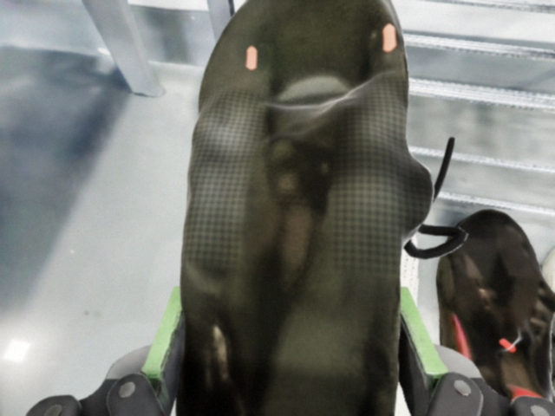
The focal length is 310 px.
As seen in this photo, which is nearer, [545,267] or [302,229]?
[302,229]

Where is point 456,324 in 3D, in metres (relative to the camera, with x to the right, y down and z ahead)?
(0.198, 0.129, 0.347)

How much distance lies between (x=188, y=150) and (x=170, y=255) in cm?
17.3

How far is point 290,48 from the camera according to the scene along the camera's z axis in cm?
17.1

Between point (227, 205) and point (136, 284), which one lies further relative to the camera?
point (136, 284)

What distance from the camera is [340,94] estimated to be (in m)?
0.161

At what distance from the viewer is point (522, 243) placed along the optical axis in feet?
1.270

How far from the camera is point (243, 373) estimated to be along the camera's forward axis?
0.347 feet

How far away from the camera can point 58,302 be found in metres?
0.397

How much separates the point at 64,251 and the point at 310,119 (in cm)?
42.8

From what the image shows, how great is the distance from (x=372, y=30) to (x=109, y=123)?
0.496 m

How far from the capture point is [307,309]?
0.350 ft

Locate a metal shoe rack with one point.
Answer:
[433,87]

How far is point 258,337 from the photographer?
0.107 metres

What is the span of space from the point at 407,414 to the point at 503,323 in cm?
14.8

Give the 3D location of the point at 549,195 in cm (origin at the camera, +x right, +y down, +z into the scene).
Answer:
(38.7, -1.8, 44.6)

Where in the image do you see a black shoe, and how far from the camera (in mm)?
(305, 131), 137 mm

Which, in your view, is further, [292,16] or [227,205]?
[292,16]

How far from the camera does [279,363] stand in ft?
0.337
